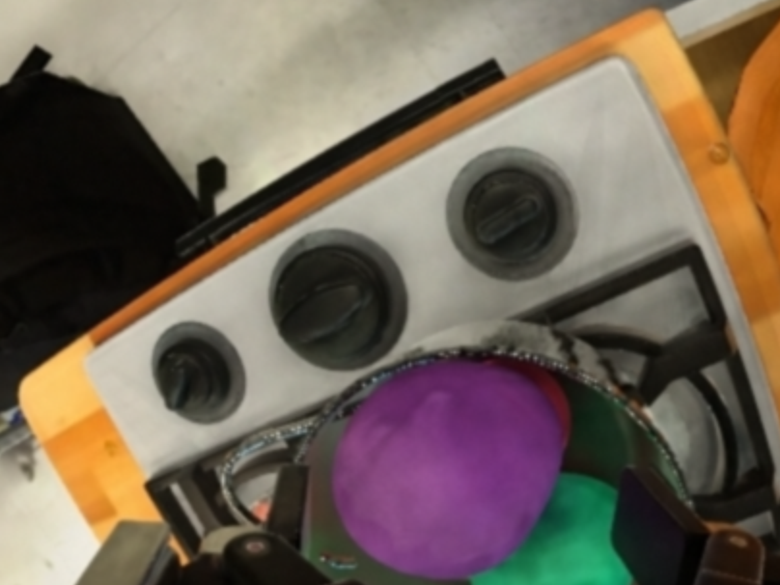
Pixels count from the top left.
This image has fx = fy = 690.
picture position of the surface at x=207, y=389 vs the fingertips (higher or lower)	higher
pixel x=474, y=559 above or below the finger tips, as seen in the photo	below
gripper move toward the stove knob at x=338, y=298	1.3 in to the left, 1.1 in up, 3.9 in forward
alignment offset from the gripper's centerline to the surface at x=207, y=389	3.6 in to the left, 0.7 in down
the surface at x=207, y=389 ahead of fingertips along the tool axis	5.2 in
